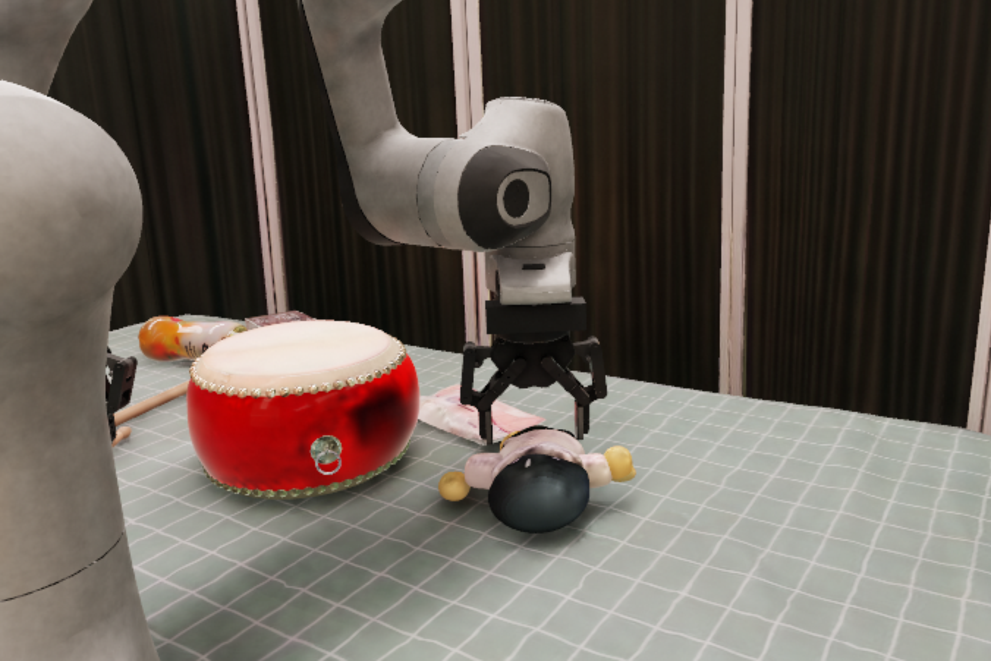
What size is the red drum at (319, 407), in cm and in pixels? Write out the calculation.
True size ≈ 23.1 cm
Edges: (187, 422), (420, 396)
Size in the image = √((420 − 187)² + (422 − 396)²) = 234 px
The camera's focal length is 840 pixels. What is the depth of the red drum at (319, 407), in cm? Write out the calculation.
Distance = focal length × true size / size in the image = 840 × 23.1 / 234 = 82.9 cm
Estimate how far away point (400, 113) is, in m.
1.56
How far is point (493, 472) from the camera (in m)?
0.78
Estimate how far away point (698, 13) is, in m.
1.33
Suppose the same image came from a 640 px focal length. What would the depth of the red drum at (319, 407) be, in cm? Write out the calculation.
Distance = focal length × true size / size in the image = 640 × 23.1 / 234 = 63.2 cm
